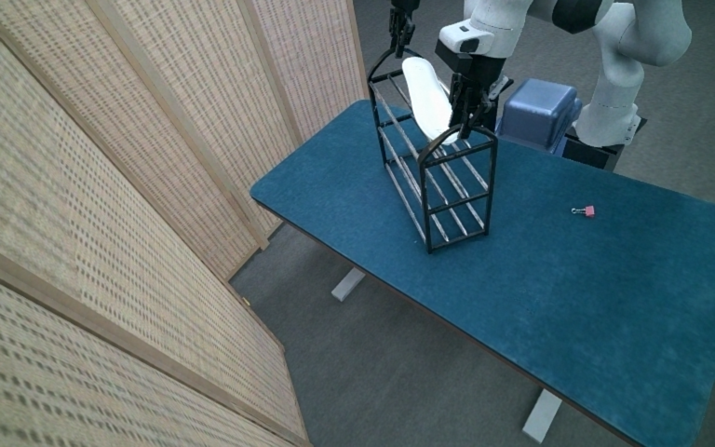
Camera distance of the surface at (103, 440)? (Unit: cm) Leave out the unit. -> 32.4
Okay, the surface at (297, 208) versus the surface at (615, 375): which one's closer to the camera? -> surface at (615, 375)
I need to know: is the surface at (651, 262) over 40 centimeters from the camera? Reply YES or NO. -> YES
